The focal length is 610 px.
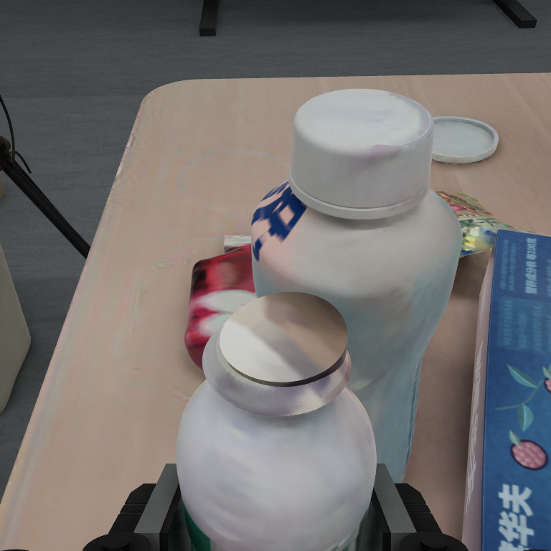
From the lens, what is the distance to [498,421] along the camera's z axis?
24.0 cm

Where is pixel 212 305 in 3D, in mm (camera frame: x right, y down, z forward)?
(-33, 15, 319)

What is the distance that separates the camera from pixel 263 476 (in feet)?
0.35

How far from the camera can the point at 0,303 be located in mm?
1146

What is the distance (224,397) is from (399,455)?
158mm

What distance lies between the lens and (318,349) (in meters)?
0.11

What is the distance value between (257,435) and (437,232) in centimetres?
10.0

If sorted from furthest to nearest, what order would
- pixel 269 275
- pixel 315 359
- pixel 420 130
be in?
pixel 269 275 → pixel 420 130 → pixel 315 359

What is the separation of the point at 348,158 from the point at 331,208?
1.6 centimetres

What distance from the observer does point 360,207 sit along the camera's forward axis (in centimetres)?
16.8

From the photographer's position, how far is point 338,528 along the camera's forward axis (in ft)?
0.38

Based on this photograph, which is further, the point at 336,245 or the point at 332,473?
the point at 336,245

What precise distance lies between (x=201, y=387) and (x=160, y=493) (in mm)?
29

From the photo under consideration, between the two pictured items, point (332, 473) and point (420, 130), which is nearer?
point (332, 473)

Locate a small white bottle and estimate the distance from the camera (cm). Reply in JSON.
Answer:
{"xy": [269, 478], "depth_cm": 10.8}

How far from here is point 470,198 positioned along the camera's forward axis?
39.2cm

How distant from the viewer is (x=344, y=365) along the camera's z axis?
0.357 feet

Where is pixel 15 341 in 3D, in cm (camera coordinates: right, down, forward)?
(-51.8, 13.1, 122.0)

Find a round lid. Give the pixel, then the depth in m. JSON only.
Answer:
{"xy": [457, 135], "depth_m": 0.513}
